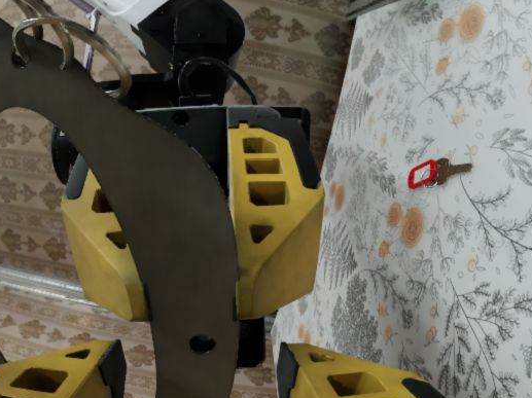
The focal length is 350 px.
<question>to reach the point at (181, 40) the gripper should move how much each direction in its frame
Measure in inches.</question>
<answer>Left by 0.7 inches, then up by 3.7 inches, then forward by 6.1 inches</answer>
<question>how much do we shift the wrist sideways to center the fingers on the key located at (423, 177)
Measure in inches.</question>
<answer>Right by 7.7 inches</answer>
<question>Need depth of the key located at (423, 177) from the camera. Measure in inches.</question>
<answer>10.8 inches</answer>
<question>Is the point at (428, 210) less than 20 inches away from the gripper tips or not? Answer yes or no.</question>
<answer>Yes</answer>
